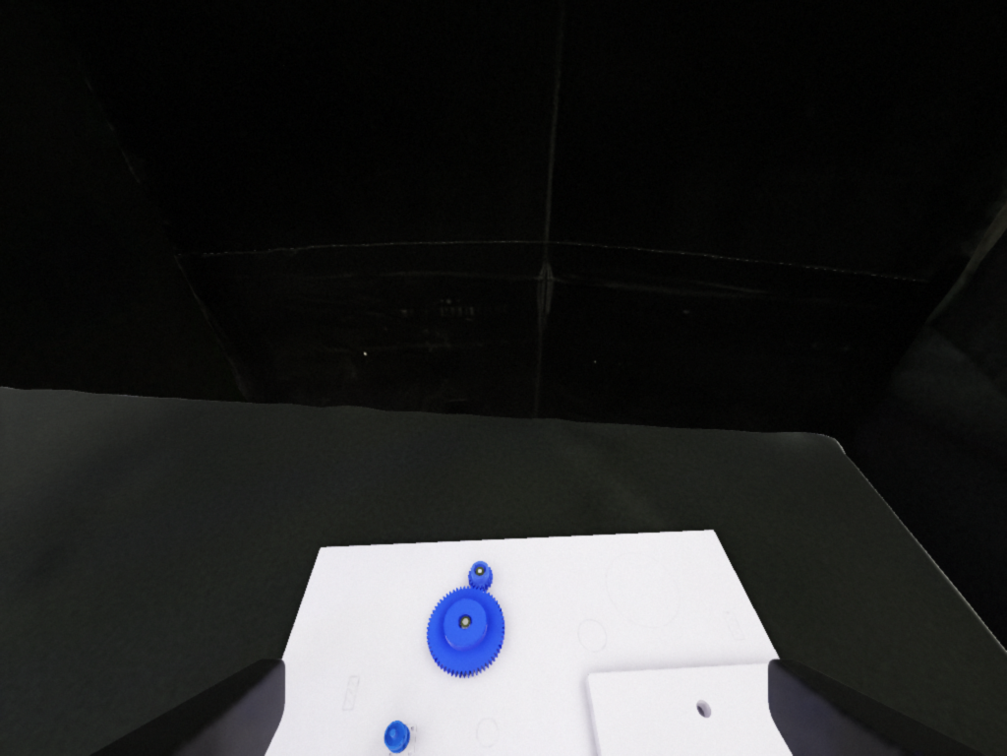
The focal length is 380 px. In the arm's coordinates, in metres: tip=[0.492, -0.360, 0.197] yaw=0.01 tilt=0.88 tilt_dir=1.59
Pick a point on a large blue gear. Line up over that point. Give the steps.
Large blue gear: pixel (478, 653)
Spot straight below the gripper: below the picture
Gap right in the picture ≈ -0.024 m
Gap up in the picture ≈ 0.077 m
Picture right, in the arm's axes = (cos(yaw), sin(yaw)) = (cos(0.01), sin(0.01)) = (1.000, 0.010)
Picture up, in the arm's axes = (-sin(yaw), cos(yaw)) = (-0.010, 1.000)
Move = gap right * picture right + gap up * picture up = -0.024 * (1.000, 0.010) + 0.077 * (-0.010, 1.000) = (-0.025, 0.077) m
Target = tip + move = (0.492, -0.360) + (-0.025, 0.077) = (0.467, -0.283) m
Length of the move = sqrt((-0.025)^2 + 0.077^2) = 0.081 m
Lined up before the move (within 0.02 m)? 0.081 >= 0.02, so no
